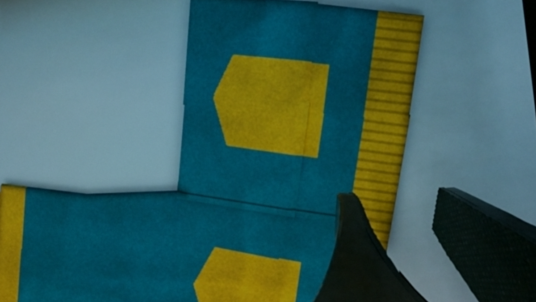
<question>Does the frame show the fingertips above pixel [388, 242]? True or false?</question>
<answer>true</answer>
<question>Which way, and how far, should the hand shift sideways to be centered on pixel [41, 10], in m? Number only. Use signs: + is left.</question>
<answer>0.234</answer>
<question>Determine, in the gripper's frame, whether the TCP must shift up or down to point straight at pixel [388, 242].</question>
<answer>down</answer>
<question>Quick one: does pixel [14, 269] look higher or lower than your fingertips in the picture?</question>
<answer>lower</answer>
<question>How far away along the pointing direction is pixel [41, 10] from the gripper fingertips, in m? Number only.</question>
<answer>0.155</answer>
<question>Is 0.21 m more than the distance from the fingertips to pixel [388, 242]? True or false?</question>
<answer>true</answer>
